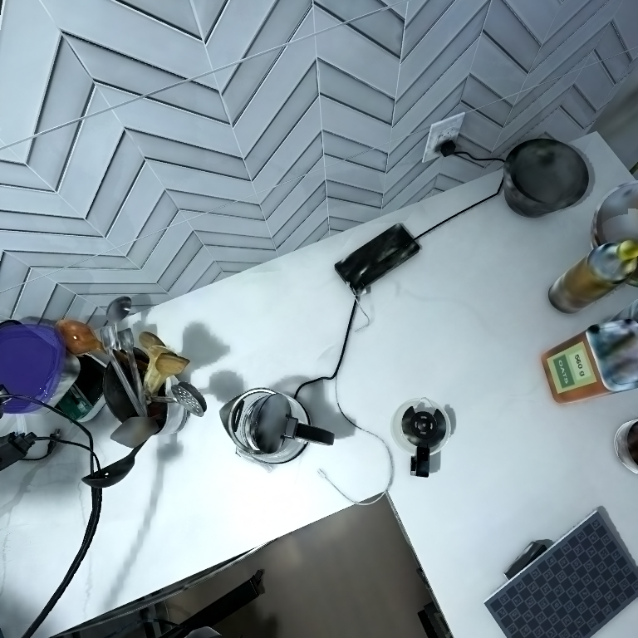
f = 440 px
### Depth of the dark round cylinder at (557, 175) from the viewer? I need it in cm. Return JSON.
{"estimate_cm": 113.7}

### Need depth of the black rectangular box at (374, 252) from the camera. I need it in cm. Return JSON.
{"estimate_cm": 112.1}

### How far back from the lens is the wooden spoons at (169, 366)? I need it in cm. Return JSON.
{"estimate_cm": 86.6}

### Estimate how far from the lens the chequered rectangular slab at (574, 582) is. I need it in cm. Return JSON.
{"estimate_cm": 85.9}

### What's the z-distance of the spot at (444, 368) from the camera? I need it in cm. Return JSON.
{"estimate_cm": 105.0}

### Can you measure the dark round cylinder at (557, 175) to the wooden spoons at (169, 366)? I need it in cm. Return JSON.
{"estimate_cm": 106.5}

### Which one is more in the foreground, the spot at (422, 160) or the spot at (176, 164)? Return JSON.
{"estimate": "spot at (176, 164)"}

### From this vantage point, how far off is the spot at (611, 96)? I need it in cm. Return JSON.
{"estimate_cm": 108.6}

